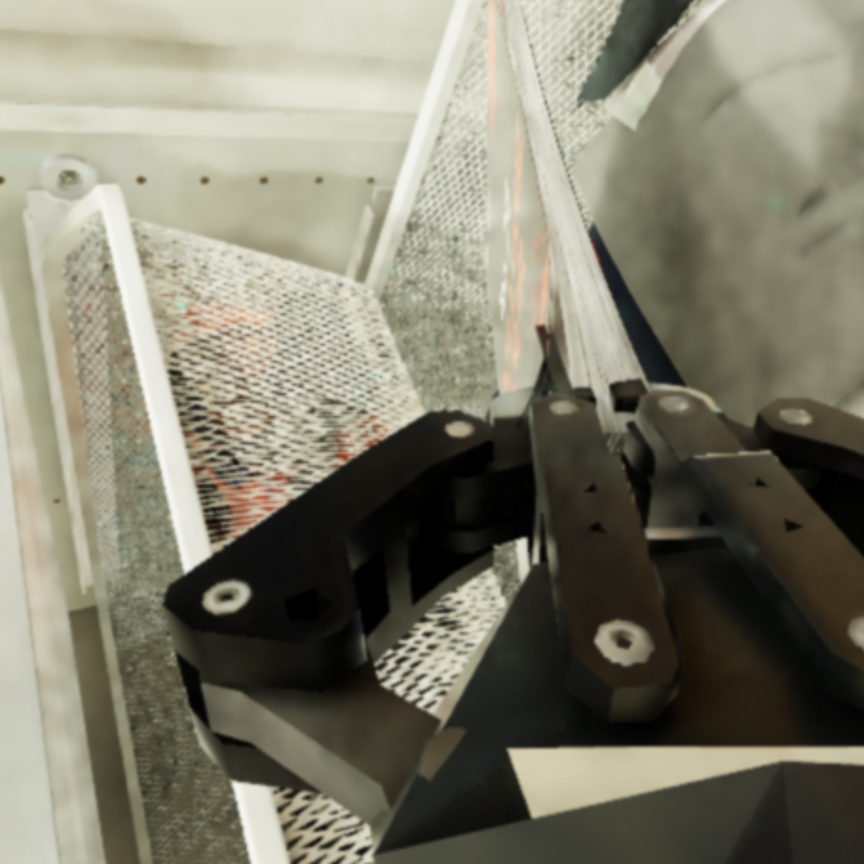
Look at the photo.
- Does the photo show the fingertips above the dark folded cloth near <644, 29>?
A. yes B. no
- B
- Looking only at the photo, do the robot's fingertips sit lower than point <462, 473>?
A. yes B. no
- B
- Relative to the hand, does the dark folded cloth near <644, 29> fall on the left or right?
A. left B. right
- B
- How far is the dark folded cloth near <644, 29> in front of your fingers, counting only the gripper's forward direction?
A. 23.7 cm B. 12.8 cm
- A
